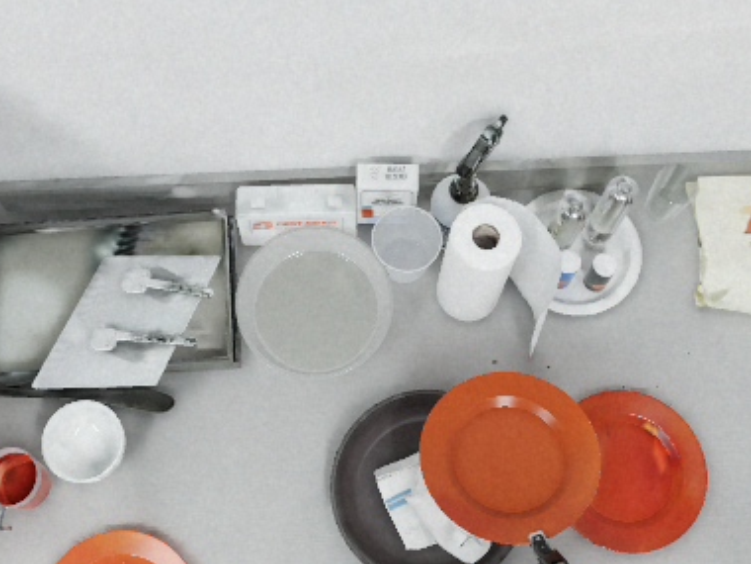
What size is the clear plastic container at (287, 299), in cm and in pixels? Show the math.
Real size ≈ 26.2 cm
Opposite edges: (235, 302), (392, 302)
Size in the image = 392 − 235 = 157 px
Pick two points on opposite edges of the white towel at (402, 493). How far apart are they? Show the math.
Real size ≈ 13.6 cm
Opposite edges: (396, 463), (414, 549)
Size in the image = √((414 − 396)² + (549 − 463)²) = 88 px
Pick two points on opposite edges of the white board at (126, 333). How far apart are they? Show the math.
Real size ≈ 21.6 cm
Opposite edges: (126, 255), (126, 385)
Size in the image = 385 − 255 = 130 px
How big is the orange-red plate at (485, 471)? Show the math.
Real size ≈ 26.0 cm
Opposite edges: (419, 458), (600, 458)
Size in the image = 600 − 419 = 181 px
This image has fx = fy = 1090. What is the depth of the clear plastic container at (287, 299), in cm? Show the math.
Depth = focal length × real size ÷ size in the image = 1090 × 26.2 ÷ 157 = 181.9 cm
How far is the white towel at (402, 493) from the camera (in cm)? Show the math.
Depth = focal length × real size ÷ size in the image = 1090 × 13.6 ÷ 88 = 168.5 cm
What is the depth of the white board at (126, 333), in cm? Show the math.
Depth = focal length × real size ÷ size in the image = 1090 × 21.6 ÷ 130 = 181.1 cm
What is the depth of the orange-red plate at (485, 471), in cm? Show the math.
Depth = focal length × real size ÷ size in the image = 1090 × 26.0 ÷ 181 = 156.6 cm
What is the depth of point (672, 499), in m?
1.75
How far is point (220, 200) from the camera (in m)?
1.93
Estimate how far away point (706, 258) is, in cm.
188.0
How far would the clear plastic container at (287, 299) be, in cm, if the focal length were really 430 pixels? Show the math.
Depth = focal length × real size ÷ size in the image = 430 × 26.2 ÷ 157 = 71.8 cm
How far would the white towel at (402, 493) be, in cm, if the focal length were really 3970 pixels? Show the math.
Depth = focal length × real size ÷ size in the image = 3970 × 13.6 ÷ 88 = 613.5 cm
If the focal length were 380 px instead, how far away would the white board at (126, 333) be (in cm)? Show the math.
Depth = focal length × real size ÷ size in the image = 380 × 21.6 ÷ 130 = 63.1 cm
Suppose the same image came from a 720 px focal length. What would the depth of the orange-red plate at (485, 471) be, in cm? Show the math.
Depth = focal length × real size ÷ size in the image = 720 × 26.0 ÷ 181 = 103.4 cm
